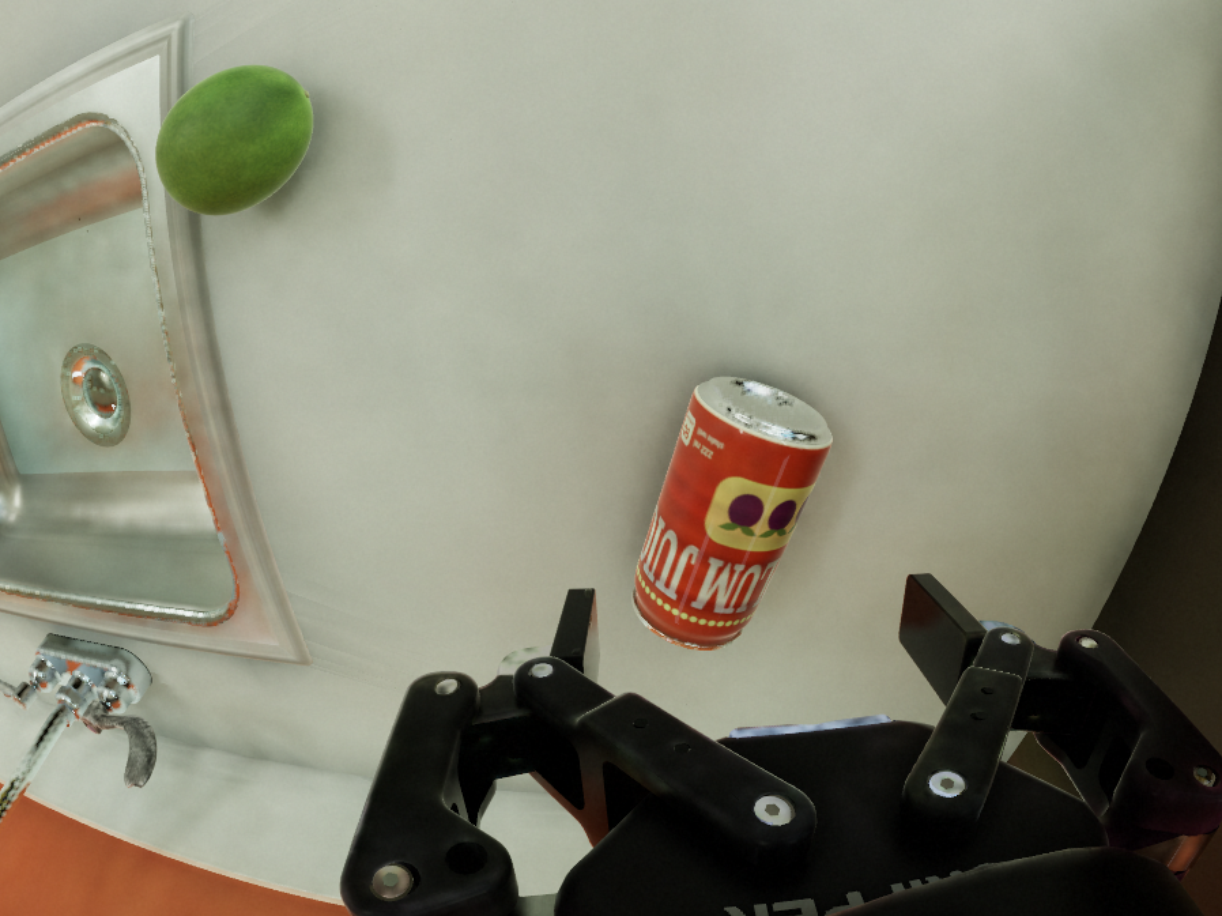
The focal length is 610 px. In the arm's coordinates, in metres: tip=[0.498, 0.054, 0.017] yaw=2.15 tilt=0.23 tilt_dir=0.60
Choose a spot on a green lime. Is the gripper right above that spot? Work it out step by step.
Green lime: at (240, 140)
Spot straight below the gripper: (723, 502)
Error right in the picture ≈ -0.156 m
Error up in the picture ≈ 0.145 m
Picture right, in the arm's axes = (cos(yaw), sin(yaw)) = (cos(2.15), sin(2.15)) = (-0.547, 0.837)
Picture up, in the arm's axes = (-sin(yaw), cos(yaw)) = (-0.837, -0.547)
Move = error right × picture right + error up × picture up = -0.156 × (-0.547, 0.837) + 0.145 × (-0.837, -0.547) = (-0.036, -0.210) m
Goal = tip + move = (0.498, 0.054) + (-0.036, -0.210) = (0.462, -0.156) m
Length of the move = √((-0.036)² + (-0.210)²) = 0.213 m
Lined up (within 0.02 m)? 0.213 ≥ 0.02, so no
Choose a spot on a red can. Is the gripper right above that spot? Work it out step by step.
Red can: at (696, 539)
Spot straight below the gripper: (723, 502)
Error right in the picture ≈ -0.009 m
Error up in the picture ≈ -0.017 m
Picture right, in the arm's axes = (cos(yaw), sin(yaw)) = (cos(2.15), sin(2.15)) = (-0.547, 0.837)
Picture up, in the arm's axes = (-sin(yaw), cos(yaw)) = (-0.837, -0.547)
Move = error right × picture right + error up × picture up = -0.009 × (-0.547, 0.837) + (-0.017) × (-0.837, -0.547) = (0.019, 0.002) m
Goal = tip + move = (0.498, 0.054) + (0.019, 0.002) = (0.517, 0.056) m
Length of the move = √(0.019² + 0.002²) = 0.019 m
Lined up (within 0.02 m)? 0.019 < 0.02, so yes
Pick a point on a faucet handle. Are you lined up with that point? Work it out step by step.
Faucet handle: at (98, 717)
Spot straight below the gripper: (723, 502)
Error right in the picture ≈ -0.417 m
Error up in the picture ≈ -0.149 m
Picture right, in the arm's axes = (cos(yaw), sin(yaw)) = (cos(2.15), sin(2.15)) = (-0.547, 0.837)
Picture up, in the arm's axes = (-sin(yaw), cos(yaw)) = (-0.837, -0.547)
Move = error right × picture right + error up × picture up = -0.417 × (-0.547, 0.837) + (-0.149) × (-0.837, -0.547) = (0.353, -0.268) m
Goal = tip + move = (0.498, 0.054) + (0.353, -0.268) = (0.851, -0.214) m
Length of the move = √(0.353² + (-0.268)²) = 0.443 m
Lined up (within 0.02 m)? 0.443 ≥ 0.02, so no
